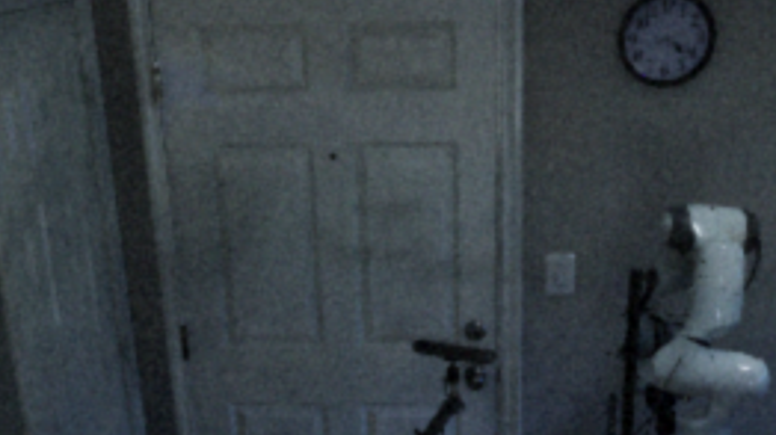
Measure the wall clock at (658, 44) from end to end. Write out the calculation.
True span: about 24.5 cm
Endpoints: (630, 73), (701, 3)
Span in the image = sqrt((701 - 630)^2 + (73 - 3)^2) = 100 px
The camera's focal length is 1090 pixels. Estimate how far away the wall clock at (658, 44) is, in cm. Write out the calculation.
Depth = focal length * true span / span in the image = 1090 * 24.5 / 100 = 267.1 cm
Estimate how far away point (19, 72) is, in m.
2.498
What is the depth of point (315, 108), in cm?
296.9
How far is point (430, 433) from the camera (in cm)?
212.5
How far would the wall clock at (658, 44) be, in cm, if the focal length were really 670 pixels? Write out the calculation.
Depth = focal length * true span / span in the image = 670 * 24.5 / 100 = 164.2 cm
